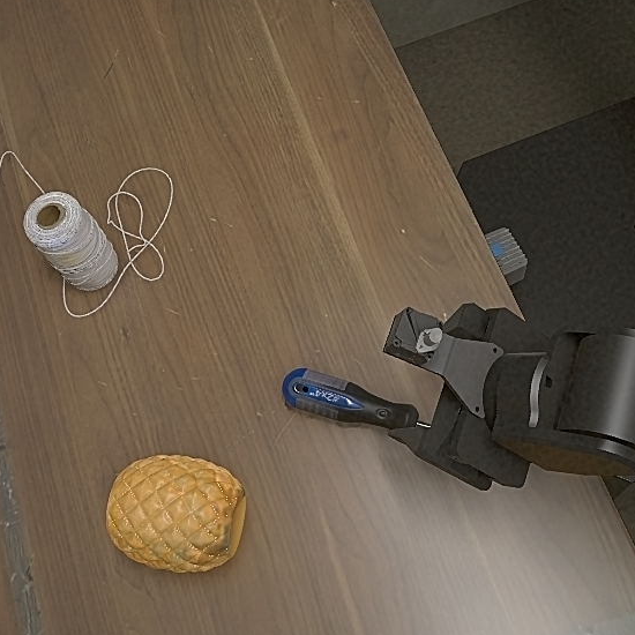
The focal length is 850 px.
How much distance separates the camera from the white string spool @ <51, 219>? I'd say 726 mm.
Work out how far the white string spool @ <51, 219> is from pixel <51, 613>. Just about 323 mm.
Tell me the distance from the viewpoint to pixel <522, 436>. About 491 mm.
